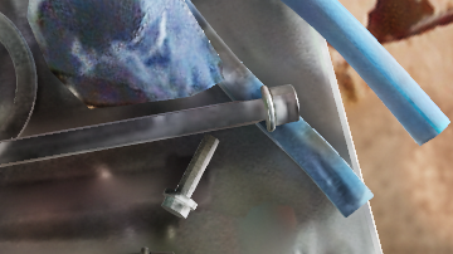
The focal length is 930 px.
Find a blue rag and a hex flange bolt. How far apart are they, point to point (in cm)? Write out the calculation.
Blue rag: at (128, 45), depth ≈ 31.2 cm
Hex flange bolt: at (208, 143), depth ≈ 32.5 cm
Gap across the image ≈ 4.4 cm
Depth gap = 32.5 − 31.2 = 1.3 cm
Distance = √(gap across the image² + depth gap²) = √(4.4² + 1.3²) = 4.6 cm
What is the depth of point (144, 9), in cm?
31.8
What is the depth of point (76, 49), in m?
0.319
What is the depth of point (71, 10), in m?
0.318
